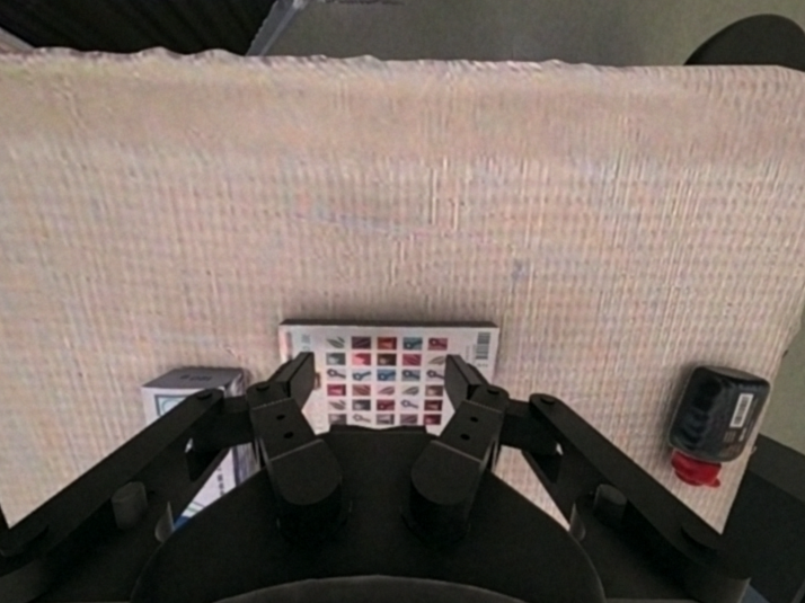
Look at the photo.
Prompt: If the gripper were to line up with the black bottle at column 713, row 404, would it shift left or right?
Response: right

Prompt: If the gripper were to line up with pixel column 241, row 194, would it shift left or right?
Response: left

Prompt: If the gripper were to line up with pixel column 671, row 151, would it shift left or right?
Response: right

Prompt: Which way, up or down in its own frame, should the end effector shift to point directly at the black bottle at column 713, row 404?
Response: down

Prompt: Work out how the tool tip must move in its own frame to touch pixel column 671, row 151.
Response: 21.4 cm right; 13.8 cm up; 6.5 cm forward

